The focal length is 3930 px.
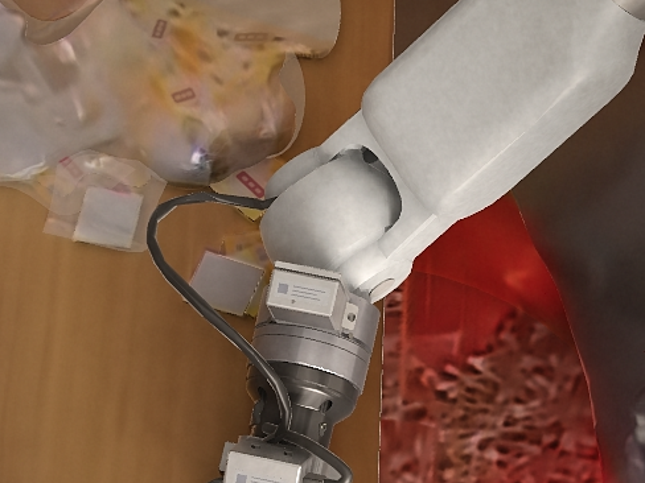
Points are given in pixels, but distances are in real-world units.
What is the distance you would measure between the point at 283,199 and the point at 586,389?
65.8 cm

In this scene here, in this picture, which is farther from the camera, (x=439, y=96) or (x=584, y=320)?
(x=584, y=320)

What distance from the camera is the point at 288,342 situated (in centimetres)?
241.6

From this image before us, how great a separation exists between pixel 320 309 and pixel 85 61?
0.367 meters

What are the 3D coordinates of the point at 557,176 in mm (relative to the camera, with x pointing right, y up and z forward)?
(181, 50, 3027)

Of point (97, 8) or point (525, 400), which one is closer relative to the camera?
point (97, 8)

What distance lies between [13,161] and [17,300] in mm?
105

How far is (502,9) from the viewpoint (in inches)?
93.40

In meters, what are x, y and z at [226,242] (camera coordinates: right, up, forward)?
(-0.063, 0.000, 2.581)

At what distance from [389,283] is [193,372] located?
0.153m

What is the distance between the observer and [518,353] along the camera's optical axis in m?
3.059

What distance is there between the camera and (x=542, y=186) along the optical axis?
3016mm

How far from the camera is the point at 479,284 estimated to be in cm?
310.6

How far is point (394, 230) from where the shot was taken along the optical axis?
2.433 meters

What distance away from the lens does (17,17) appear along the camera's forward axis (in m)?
2.687

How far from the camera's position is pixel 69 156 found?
8.595 feet

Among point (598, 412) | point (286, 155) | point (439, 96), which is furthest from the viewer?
point (598, 412)
